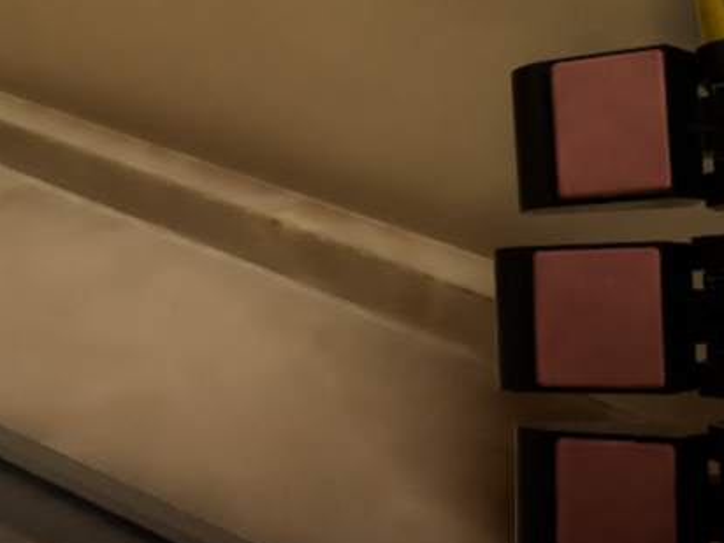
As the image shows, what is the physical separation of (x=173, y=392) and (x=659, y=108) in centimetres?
13.2

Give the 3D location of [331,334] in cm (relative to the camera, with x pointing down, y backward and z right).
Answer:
(1.8, -22.0, -0.9)

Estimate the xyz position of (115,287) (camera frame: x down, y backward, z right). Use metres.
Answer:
(0.005, -0.231, -0.073)

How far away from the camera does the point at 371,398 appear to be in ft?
0.662

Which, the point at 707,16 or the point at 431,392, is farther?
the point at 431,392

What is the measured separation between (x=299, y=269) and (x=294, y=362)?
3.5cm

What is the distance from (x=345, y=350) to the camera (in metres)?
0.215

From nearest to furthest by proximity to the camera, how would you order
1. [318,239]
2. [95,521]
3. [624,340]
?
[624,340] → [95,521] → [318,239]

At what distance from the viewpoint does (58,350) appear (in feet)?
0.686

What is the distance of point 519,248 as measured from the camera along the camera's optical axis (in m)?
0.142

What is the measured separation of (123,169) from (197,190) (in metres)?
0.029

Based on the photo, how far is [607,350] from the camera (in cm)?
13.5

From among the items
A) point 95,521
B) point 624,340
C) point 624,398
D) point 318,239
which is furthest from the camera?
point 318,239

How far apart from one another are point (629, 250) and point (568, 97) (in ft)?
0.092

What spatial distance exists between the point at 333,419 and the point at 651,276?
3.56 inches

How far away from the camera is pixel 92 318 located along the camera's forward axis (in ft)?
0.720

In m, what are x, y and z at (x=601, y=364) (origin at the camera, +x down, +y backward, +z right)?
(0.016, -0.135, 0.040)

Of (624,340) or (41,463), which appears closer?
(624,340)

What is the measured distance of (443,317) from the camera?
217 millimetres

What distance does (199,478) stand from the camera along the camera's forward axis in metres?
0.179

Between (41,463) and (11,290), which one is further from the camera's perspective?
(11,290)

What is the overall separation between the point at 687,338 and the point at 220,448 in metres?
0.106

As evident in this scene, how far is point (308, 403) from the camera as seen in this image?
0.199 m
